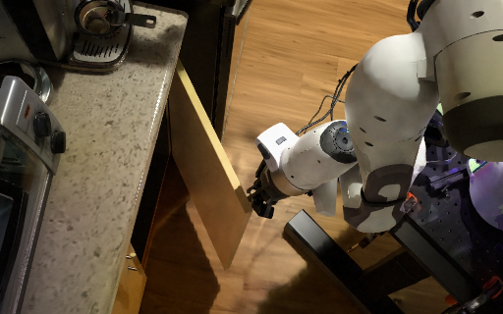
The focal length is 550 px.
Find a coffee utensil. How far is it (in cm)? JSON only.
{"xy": [97, 19], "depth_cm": 100.7}
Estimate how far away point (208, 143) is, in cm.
112.4
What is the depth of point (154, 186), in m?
1.685
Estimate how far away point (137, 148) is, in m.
0.947
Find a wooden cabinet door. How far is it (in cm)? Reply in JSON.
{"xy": [205, 183], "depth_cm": 134.5}
